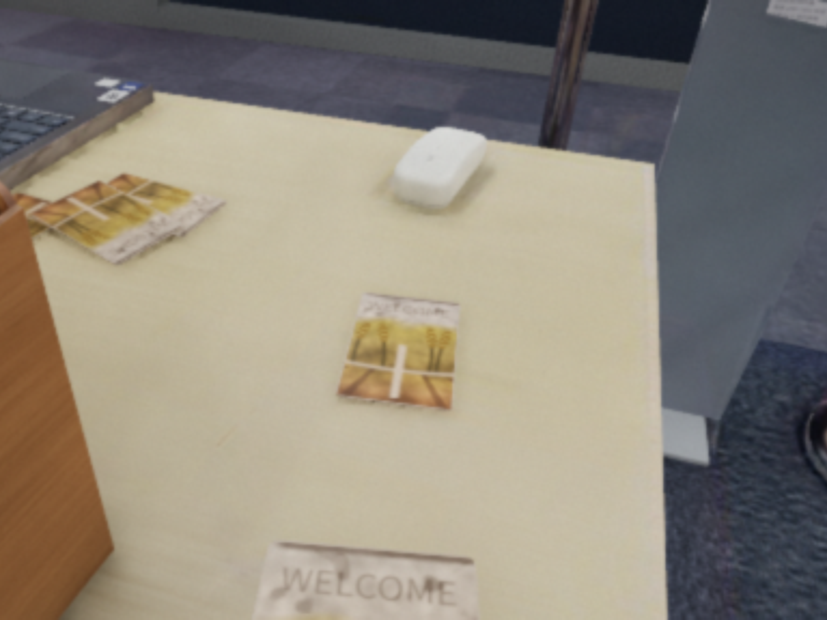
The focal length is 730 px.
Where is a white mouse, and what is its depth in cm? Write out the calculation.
Pixel: (442, 175)
Endpoints: (413, 146), (463, 184)
Apparent span = √((463 - 413)² + (184 - 146)²) = 63 px
Actual span ≈ 4.3 cm
Distance from the camera = focal length · actual span / apparent span = 730 · 4.3 / 63 = 49.8 cm
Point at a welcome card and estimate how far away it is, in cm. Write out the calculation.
Pixel: (416, 373)
Endpoints: (349, 343), (456, 357)
Apparent span = √((456 - 349)² + (357 - 343)²) = 108 px
Actual span ≈ 5.4 cm
Distance from the camera = focal length · actual span / apparent span = 730 · 5.4 / 108 = 36.5 cm
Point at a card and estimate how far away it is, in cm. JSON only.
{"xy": [177, 201], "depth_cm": 48.2}
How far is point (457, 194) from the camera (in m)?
0.506
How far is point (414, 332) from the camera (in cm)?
37.3
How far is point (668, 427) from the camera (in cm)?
136.4
